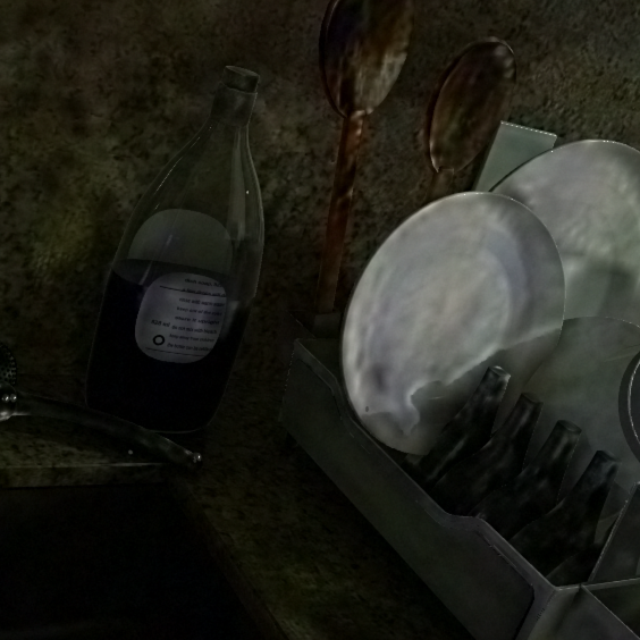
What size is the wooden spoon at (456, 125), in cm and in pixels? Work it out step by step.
Actual size ≈ 10.9 cm
Edge pixels: (432, 175), (500, 39)
Apparent size = √((500 - 432)² + (175 - 39)²) = 152 px
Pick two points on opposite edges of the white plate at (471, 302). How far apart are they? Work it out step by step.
Actual size ≈ 19.9 cm
Edge pixels: (371, 433), (528, 207)
Apparent size = √((528 - 371)² + (433 - 207)²) = 275 px
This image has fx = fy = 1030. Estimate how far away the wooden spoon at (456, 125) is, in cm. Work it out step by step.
Depth = focal length · actual size / apparent size = 1030 · 10.9 / 152 = 73.9 cm
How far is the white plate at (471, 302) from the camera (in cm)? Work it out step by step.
Depth = focal length · actual size / apparent size = 1030 · 19.9 / 275 = 74.5 cm
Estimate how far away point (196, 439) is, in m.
0.81
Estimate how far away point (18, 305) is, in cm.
79.5
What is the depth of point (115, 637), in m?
0.81
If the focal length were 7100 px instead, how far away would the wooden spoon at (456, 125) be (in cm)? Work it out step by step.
Depth = focal length · actual size / apparent size = 7100 · 10.9 / 152 = 509.1 cm
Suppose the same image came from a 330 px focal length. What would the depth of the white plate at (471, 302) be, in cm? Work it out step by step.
Depth = focal length · actual size / apparent size = 330 · 19.9 / 275 = 23.9 cm
